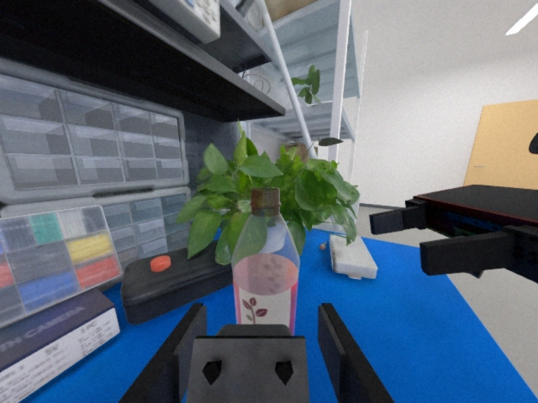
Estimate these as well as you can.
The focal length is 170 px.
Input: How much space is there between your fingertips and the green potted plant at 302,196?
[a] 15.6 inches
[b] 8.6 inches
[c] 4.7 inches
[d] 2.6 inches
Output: [b]
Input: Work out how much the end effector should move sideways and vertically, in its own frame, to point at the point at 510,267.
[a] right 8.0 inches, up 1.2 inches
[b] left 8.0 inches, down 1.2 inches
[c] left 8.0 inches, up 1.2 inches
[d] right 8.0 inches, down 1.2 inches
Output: [a]
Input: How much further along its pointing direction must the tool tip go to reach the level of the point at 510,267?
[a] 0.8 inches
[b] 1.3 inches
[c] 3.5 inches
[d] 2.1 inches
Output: [a]
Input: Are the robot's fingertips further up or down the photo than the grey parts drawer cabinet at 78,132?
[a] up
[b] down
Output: [b]
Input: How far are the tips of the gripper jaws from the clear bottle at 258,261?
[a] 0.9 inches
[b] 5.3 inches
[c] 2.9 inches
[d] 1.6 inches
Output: [d]
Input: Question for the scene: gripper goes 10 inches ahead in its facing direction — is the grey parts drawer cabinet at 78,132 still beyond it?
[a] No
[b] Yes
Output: [a]
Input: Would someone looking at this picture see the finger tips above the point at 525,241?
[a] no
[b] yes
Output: [a]
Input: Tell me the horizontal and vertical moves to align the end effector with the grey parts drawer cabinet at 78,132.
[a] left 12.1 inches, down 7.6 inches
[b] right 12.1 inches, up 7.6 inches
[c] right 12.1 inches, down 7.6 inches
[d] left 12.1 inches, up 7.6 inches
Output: [d]
